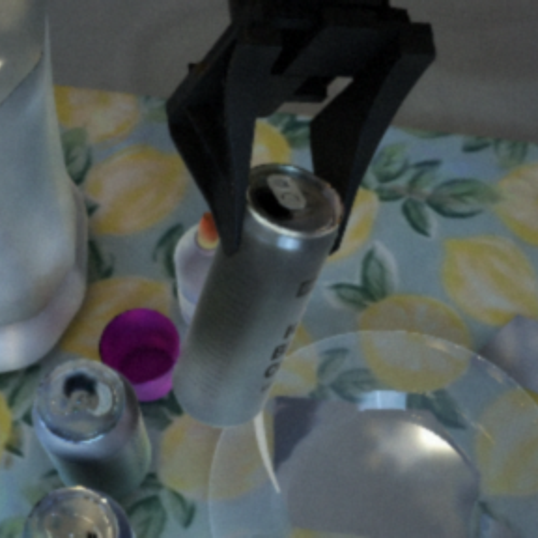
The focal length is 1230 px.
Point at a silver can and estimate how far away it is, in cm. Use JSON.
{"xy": [299, 219], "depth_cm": 61.8}
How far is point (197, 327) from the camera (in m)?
0.674
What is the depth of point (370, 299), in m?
0.883
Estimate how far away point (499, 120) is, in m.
1.810
